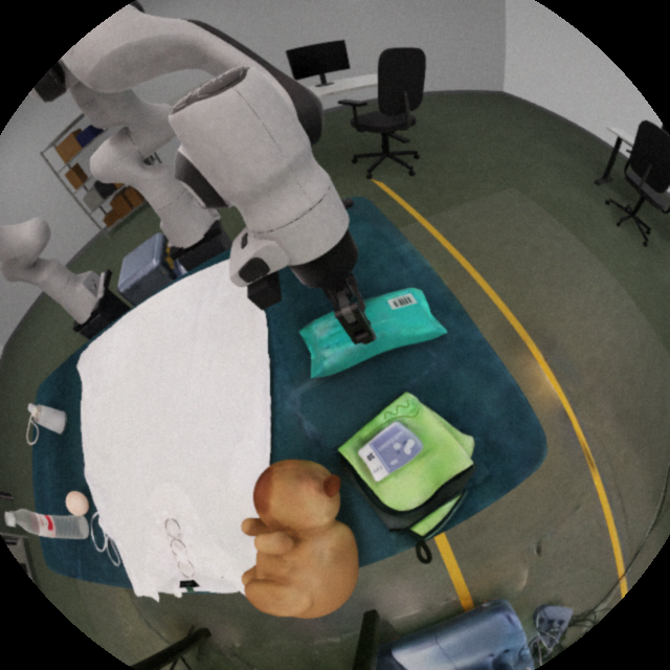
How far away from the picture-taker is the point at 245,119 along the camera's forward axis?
12.6 cm

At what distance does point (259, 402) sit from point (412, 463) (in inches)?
9.79

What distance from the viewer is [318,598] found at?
0.18m

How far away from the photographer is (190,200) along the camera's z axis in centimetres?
58.3

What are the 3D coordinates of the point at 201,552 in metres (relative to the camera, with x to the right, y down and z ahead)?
(-0.218, 0.355, 0.299)

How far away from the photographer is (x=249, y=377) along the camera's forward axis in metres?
0.43

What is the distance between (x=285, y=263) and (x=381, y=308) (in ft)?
0.67

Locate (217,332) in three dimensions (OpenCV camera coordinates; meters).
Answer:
(-0.232, -0.005, 0.496)

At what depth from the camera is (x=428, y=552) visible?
0.26m

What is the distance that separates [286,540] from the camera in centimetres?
21.1

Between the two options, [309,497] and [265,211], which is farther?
[309,497]

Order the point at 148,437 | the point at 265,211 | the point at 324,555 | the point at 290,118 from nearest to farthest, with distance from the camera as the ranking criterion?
1. the point at 290,118
2. the point at 265,211
3. the point at 324,555
4. the point at 148,437

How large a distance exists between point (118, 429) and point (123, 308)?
0.58 meters

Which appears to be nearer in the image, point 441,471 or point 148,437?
point 441,471

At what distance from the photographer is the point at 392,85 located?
123.3 cm

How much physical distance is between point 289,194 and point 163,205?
580 millimetres

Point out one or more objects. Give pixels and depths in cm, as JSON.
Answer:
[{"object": "white handheld steamer", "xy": [50, 416], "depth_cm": 42.6}, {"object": "white cloth", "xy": [195, 462], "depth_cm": 38.1}, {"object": "brown plush animal", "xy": [317, 573], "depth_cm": 19.7}, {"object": "green cloth pouch", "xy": [445, 455], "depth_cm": 29.8}]

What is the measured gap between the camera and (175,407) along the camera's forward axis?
1.431ft
